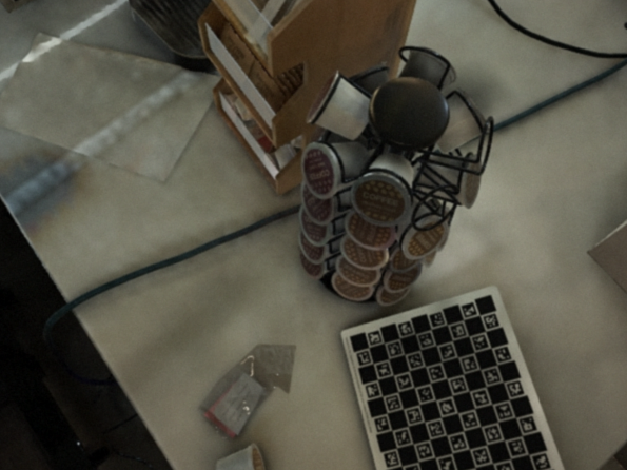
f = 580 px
[INFO] the coffee pod carousel seen at (415,119) to the flat rectangular sheet seen at (41,101) straight line: 623 millimetres
[INFO] the coffee pod carousel seen at (415,119) camera distance: 461 millimetres
[INFO] estimated depth of the clear plastic packet seen at (258,364): 701 millimetres
[INFO] estimated 3D distance, the checkered calibration board seen at (418,384) to the clear plastic packet seen at (258,364): 193 millimetres
[INFO] estimated depth of pixel (344,390): 715 millimetres
